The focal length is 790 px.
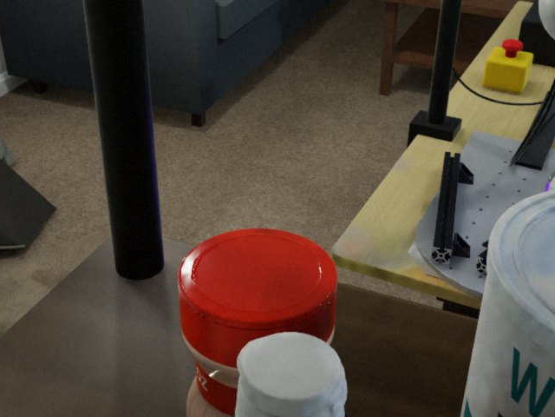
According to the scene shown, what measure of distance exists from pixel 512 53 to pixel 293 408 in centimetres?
146.7

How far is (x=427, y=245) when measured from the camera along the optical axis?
110.8cm

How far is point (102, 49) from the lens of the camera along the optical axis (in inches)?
15.50

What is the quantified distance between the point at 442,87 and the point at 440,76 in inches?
0.77

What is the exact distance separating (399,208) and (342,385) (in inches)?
40.05

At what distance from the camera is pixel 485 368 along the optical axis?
25.8 cm

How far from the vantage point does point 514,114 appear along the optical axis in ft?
4.845

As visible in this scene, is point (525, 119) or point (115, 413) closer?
point (115, 413)

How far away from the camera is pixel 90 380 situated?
39.9 cm

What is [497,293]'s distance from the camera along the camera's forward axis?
0.241 metres

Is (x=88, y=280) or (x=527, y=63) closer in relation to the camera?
(x=88, y=280)

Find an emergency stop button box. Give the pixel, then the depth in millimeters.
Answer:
[513,71], 1528 millimeters

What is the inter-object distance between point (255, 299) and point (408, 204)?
99.1cm

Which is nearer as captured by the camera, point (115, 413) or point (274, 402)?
point (274, 402)

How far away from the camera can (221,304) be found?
0.242 meters

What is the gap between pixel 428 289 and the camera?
1060 millimetres

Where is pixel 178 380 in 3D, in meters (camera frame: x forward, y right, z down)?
(0.400, -0.050, 0.086)

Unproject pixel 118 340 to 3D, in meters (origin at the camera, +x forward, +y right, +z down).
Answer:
(0.425, -0.085, 0.070)
